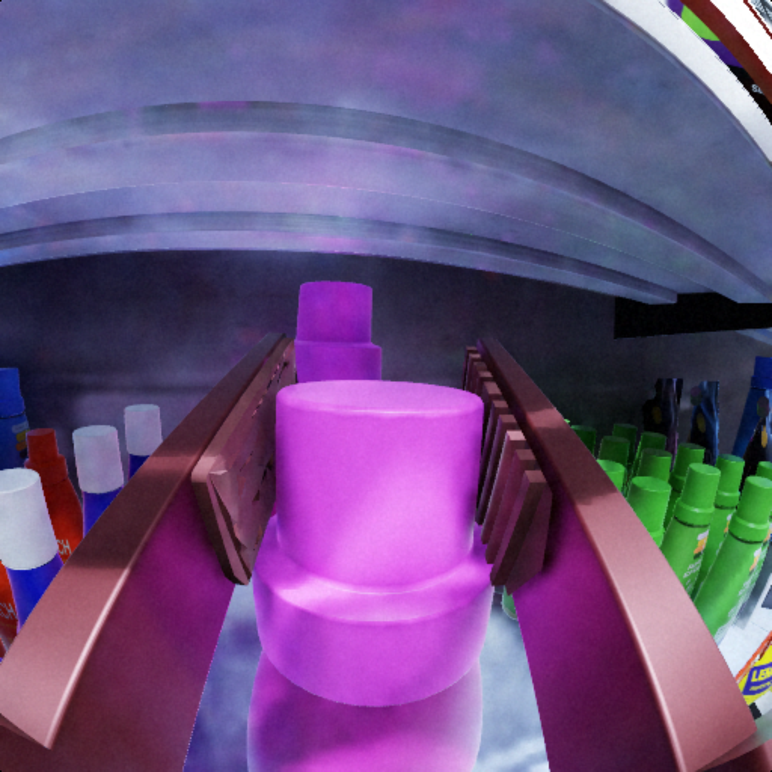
the green bottle @ (719,591) left-right relation to gripper ... Right
Up/down (gripper camera) from the gripper axis to the green bottle @ (719,591) ... Down
the green bottle @ (719,591) depth from viewpoint ... 7 inches
